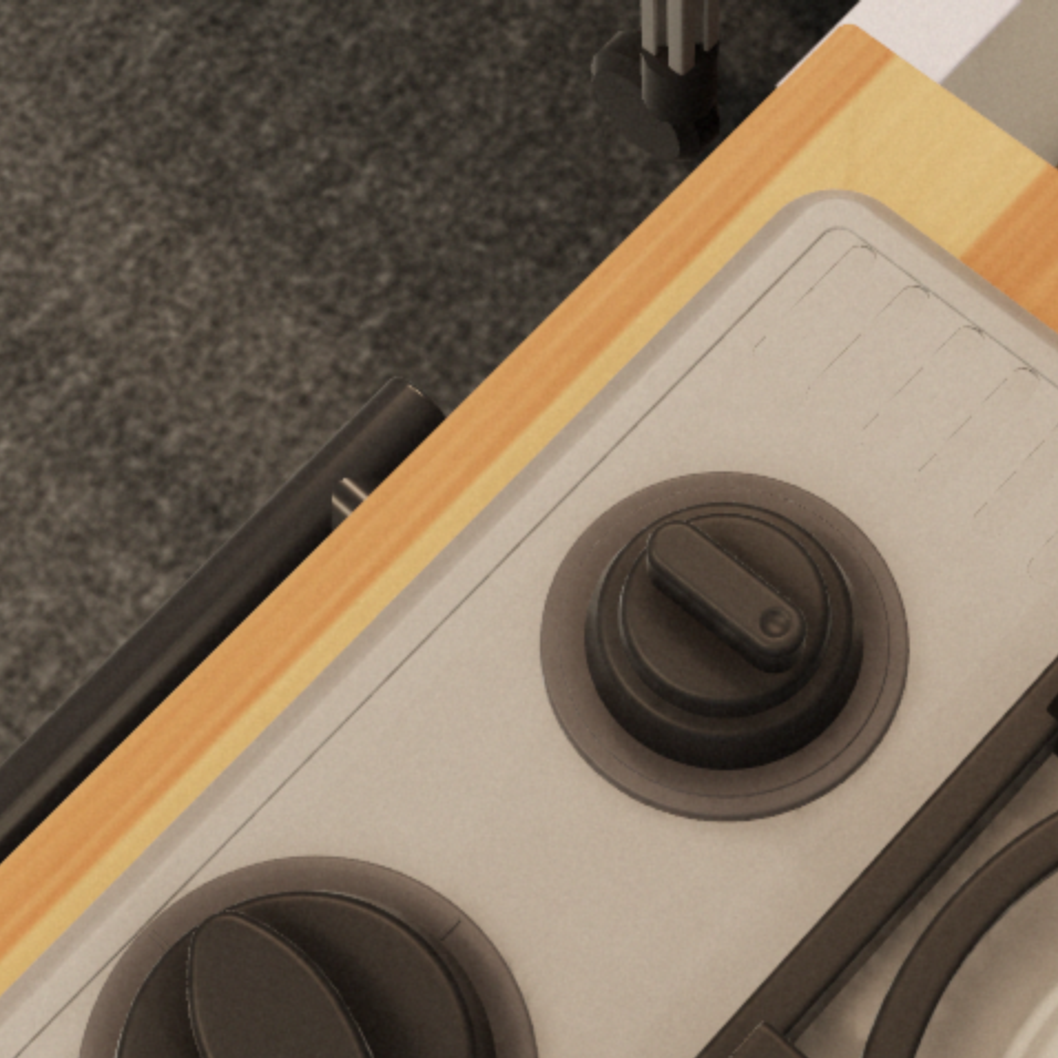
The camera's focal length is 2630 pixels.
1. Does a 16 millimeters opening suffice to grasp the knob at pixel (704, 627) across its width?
no
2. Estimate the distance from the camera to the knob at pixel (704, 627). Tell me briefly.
The depth is 334 millimeters.
